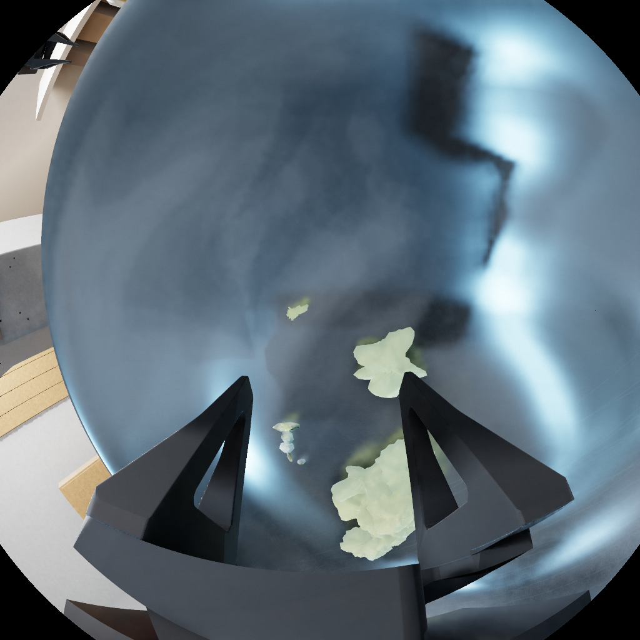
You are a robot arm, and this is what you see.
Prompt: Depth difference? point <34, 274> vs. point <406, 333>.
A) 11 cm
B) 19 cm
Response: B

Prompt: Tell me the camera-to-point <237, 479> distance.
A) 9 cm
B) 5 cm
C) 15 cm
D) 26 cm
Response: A

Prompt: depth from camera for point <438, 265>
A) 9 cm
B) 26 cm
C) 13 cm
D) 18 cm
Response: A

